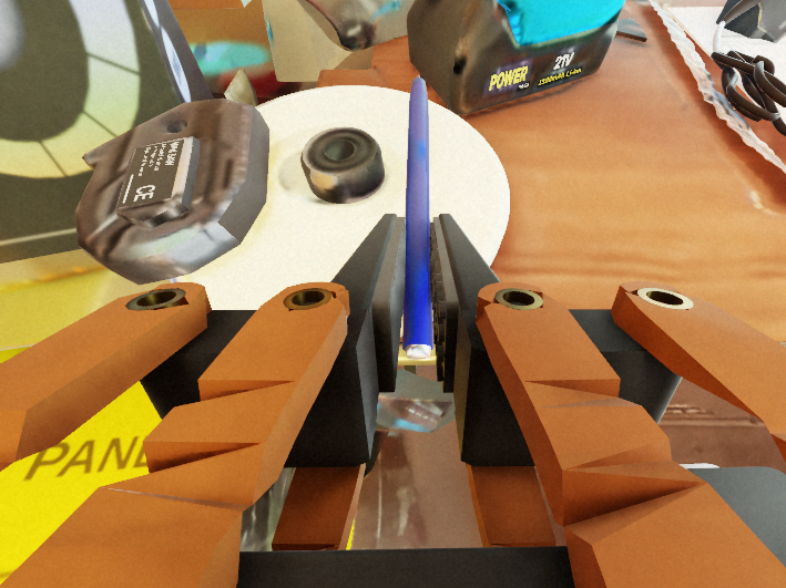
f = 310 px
The lateral shift required before the jaws line up with the black cable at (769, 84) is 18.3 cm right.
To touch the dark grey cover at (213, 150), the robot must shift its gripper 7.8 cm left, 3.0 cm up and 2.7 cm forward.
Relative to the camera, the black cable sits at a depth of 15.9 cm.
As shown by the wrist cam, the gripper reaches the black cable in aim by moving up.
